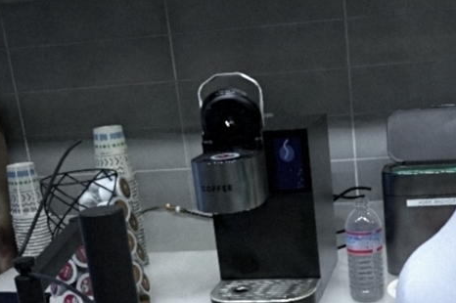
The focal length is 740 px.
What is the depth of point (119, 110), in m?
1.758
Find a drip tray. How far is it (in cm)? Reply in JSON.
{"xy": [299, 301], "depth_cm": 132.8}
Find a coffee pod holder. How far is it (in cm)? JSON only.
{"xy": [89, 191], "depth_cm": 142.6}
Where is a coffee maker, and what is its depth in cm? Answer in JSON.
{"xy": [287, 174], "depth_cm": 136.8}
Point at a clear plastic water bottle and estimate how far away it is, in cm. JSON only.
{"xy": [358, 258], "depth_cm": 135.0}
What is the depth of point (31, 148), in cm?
182.1
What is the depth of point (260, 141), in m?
1.347
